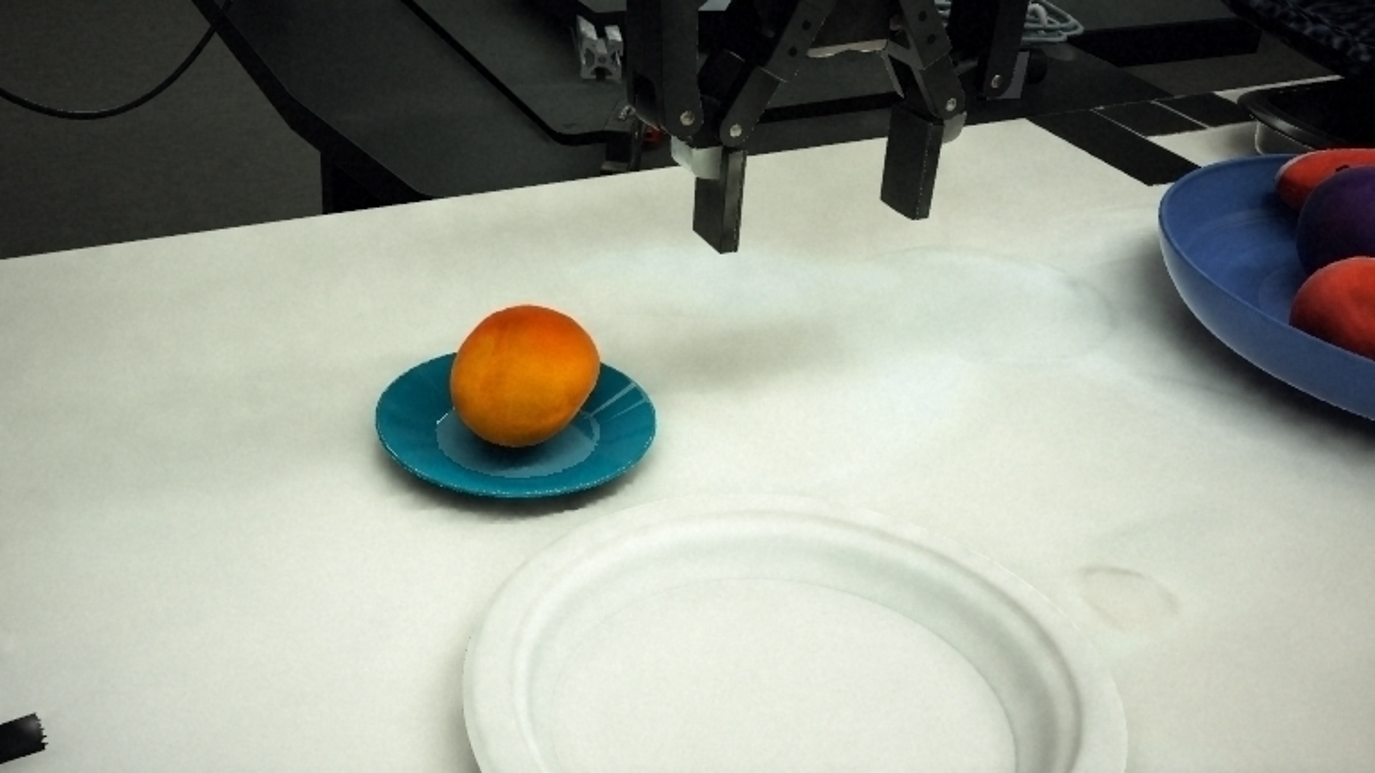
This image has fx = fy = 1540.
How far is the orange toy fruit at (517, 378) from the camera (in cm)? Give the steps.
True size ≈ 5.1 cm
Opposite edges: (469, 427), (574, 322)
Size in pixels = sqrt((574 - 469)^2 + (427 - 322)^2) = 148 px
Depth = focal length * true size / size in pixels = 1540 * 5.1 / 148 = 53.1 cm
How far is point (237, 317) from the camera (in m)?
0.609
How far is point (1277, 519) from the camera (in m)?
0.539
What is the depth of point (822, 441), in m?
0.562
